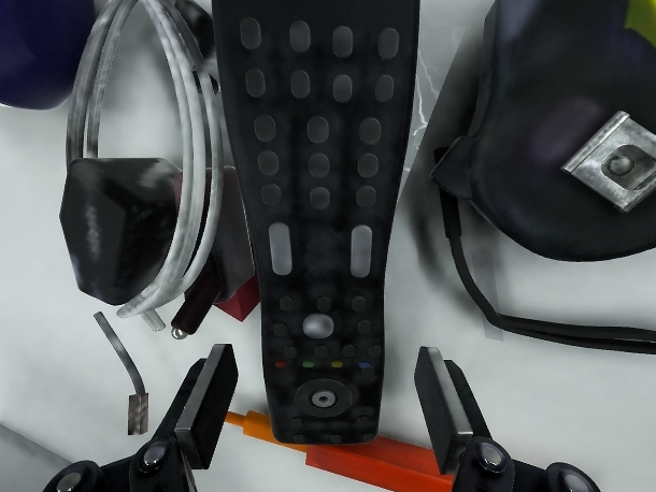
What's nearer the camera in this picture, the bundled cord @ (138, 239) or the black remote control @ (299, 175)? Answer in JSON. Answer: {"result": "black remote control"}
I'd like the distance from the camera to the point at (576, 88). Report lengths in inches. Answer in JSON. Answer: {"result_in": 3.3}
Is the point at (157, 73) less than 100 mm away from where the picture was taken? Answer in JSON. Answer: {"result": false}
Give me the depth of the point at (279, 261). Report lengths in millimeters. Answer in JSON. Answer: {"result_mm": 100}
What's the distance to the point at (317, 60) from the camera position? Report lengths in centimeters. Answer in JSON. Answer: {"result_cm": 7.5}
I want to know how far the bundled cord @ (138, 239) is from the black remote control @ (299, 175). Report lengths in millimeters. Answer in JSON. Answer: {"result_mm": 71}
